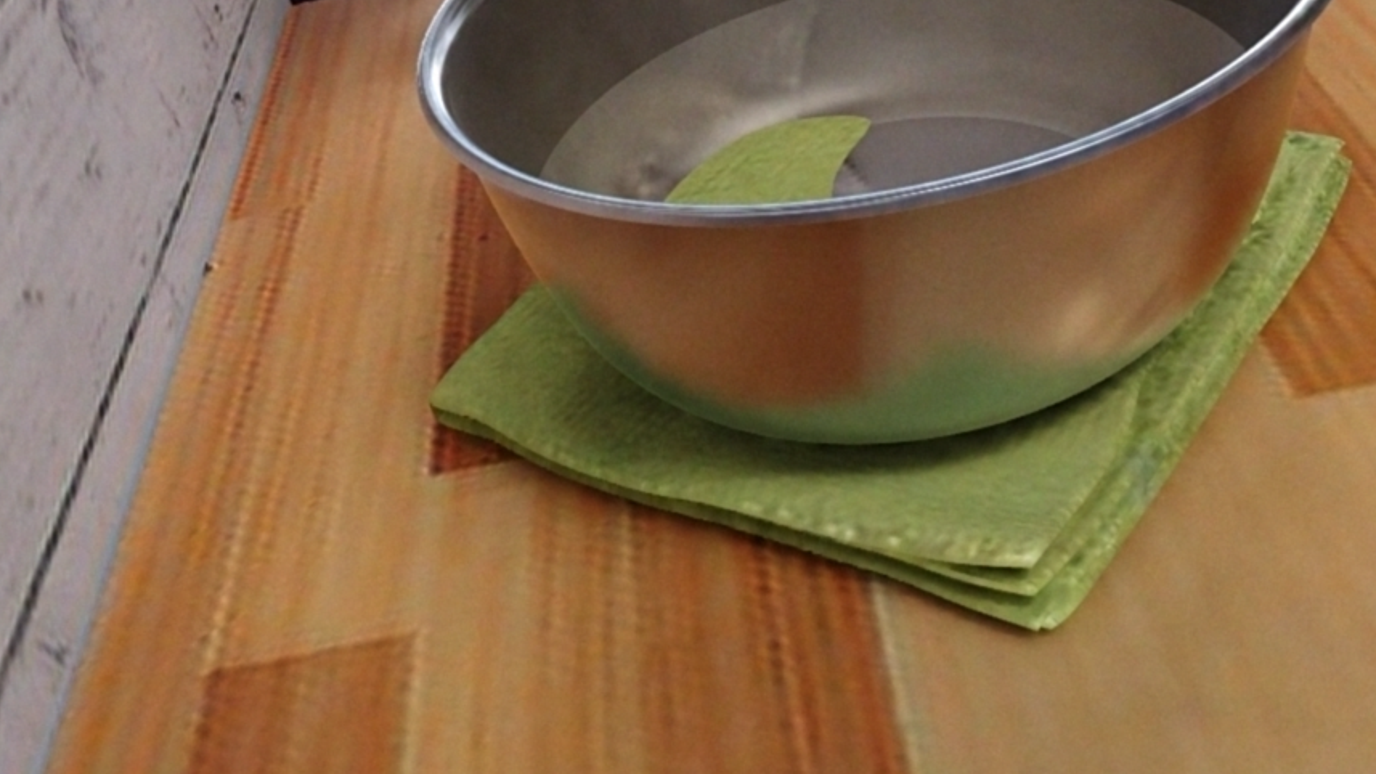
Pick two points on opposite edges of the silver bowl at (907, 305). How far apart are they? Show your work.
Real size ~ 9.6 cm
Opposite edges: (457, 159), (1276, 159)
Size in the image = 1276 - 457 = 819 px
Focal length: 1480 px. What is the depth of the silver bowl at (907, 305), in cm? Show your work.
Depth = focal length * real size / size in the image = 1480 * 9.6 / 819 = 17.3 cm
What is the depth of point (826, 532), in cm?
18.7
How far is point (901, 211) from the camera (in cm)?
15.1
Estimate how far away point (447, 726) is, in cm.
18.7
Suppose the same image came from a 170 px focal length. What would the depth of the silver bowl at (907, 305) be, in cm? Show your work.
Depth = focal length * real size / size in the image = 170 * 9.6 / 819 = 2.0 cm
